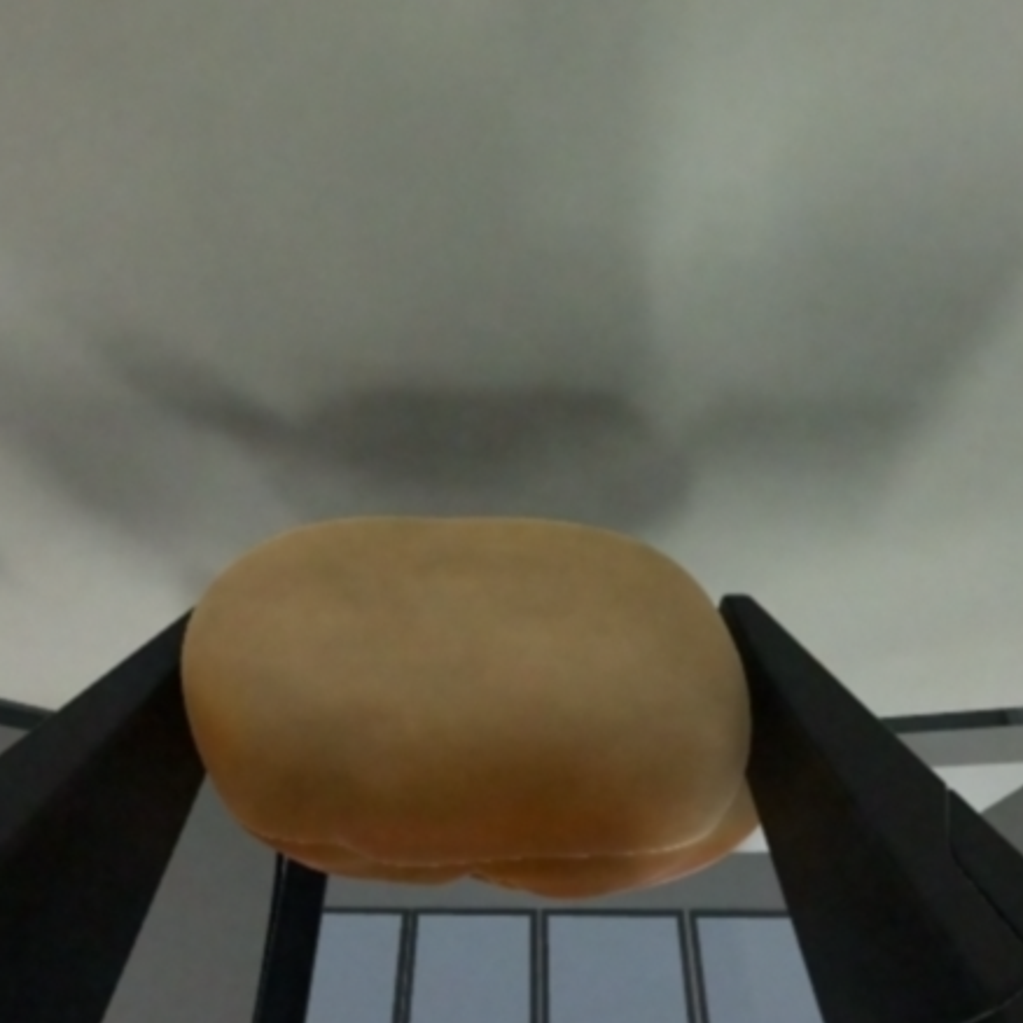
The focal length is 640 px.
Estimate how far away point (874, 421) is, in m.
0.130
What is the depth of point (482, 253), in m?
0.096
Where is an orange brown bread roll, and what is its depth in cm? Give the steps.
Position in the image: (475, 750)
Endpoints: (184, 702), (749, 712)
Size in pixels = √((749 - 184)² + (712 - 702)²) = 565 px
Actual size ≈ 6.7 cm
Distance = focal length × actual size / size in pixels = 640 × 6.7 / 565 = 7.6 cm
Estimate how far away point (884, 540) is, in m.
0.173
